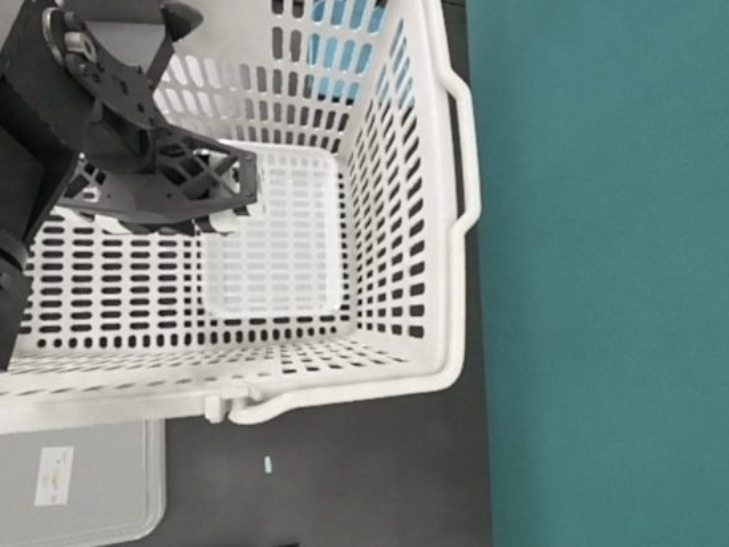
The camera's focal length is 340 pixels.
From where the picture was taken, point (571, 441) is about 45.1 centimetres away.
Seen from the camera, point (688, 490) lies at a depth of 30.4 centimetres.
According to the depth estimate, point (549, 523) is 47.7 centimetres from the camera.
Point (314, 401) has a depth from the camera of 19.2 centimetres.
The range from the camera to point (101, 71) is 17.9 centimetres.
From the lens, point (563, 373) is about 47.7 centimetres away.
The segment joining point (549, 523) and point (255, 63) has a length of 71.8 centimetres.
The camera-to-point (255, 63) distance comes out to 35.8 centimetres.
